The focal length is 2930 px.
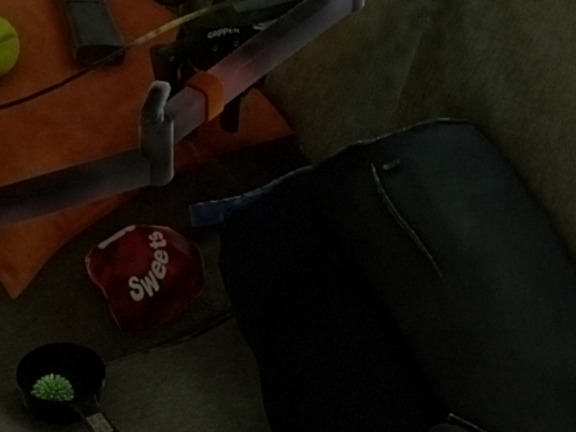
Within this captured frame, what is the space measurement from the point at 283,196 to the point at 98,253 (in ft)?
0.65

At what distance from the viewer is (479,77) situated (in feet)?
9.04

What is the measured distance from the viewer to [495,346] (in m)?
2.59

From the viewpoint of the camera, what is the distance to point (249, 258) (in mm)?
2803

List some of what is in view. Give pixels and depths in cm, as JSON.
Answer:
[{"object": "black measuring cup", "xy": [80, 365], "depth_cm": 281.7}, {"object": "long grey box", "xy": [87, 20], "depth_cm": 297.4}, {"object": "black cushion", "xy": [513, 342], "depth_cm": 258.5}]

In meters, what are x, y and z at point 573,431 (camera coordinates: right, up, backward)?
(0.248, -0.187, -2.540)

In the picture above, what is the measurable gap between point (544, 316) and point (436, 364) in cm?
10.7

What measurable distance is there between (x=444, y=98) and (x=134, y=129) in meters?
0.32

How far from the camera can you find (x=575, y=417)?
254.7cm

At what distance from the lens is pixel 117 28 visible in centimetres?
301.6

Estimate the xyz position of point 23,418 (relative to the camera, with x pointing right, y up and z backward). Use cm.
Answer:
(-25.0, -19.1, -277.2)

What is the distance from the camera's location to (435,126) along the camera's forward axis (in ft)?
8.89

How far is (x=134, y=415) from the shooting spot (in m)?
2.78

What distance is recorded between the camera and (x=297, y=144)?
9.845ft

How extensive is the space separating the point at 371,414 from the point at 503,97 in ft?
1.08
